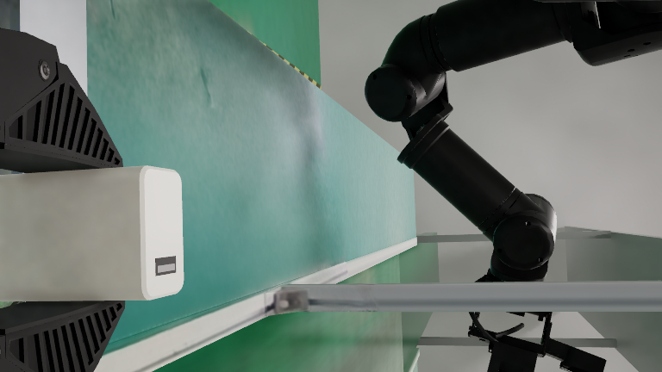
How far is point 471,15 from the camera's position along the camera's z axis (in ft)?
2.42

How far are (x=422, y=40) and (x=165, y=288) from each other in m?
0.64

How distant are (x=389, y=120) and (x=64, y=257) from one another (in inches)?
26.51

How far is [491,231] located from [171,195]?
686 millimetres

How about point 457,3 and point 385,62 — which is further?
point 385,62

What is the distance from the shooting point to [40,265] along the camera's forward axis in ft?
0.61

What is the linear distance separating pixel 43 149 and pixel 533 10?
643 mm

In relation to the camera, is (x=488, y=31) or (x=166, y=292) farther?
(x=488, y=31)

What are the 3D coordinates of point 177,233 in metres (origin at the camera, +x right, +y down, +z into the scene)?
(-0.048, 0.015, 0.199)

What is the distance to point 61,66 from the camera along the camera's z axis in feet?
0.55

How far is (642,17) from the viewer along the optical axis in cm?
63.3

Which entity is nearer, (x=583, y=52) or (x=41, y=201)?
(x=41, y=201)

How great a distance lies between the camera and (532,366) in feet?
2.58

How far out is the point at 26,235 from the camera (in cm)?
18.8

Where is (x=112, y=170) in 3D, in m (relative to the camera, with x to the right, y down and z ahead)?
(-0.064, -0.005, 0.184)

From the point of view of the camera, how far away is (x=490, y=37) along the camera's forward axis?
73.1 cm

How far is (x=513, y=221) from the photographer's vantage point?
0.80 meters
